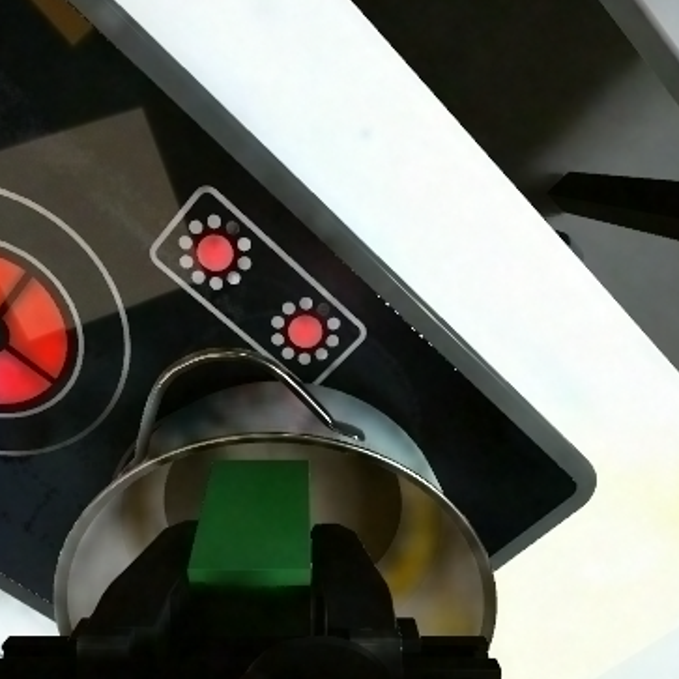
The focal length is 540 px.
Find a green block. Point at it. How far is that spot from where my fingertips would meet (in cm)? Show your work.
Where the fingertips would meet: at (261, 559), depth ≈ 14.9 cm
Green block: at (274, 590), depth ≈ 11.6 cm
Forward = object depth - fingertip depth = 11.6 - 14.9 = -3.3 cm
Right of the fingertips ≈ 0.5 cm
Down from the fingertips ≈ -0.5 cm
Total distance = √(forward² + right² + down²) = √((-3.3)² + 0.5² + (-0.5)²) = 3.4 cm
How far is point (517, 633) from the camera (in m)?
0.225
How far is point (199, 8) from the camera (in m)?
0.143
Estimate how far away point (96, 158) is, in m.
0.153
